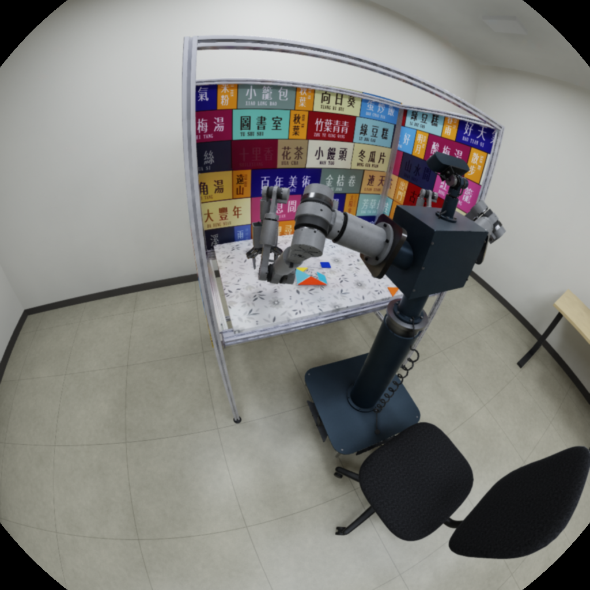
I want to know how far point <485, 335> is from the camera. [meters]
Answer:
2.02 m
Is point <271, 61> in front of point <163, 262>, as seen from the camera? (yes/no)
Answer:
yes
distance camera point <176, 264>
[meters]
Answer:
2.17 m
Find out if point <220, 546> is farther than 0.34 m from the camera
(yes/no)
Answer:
yes
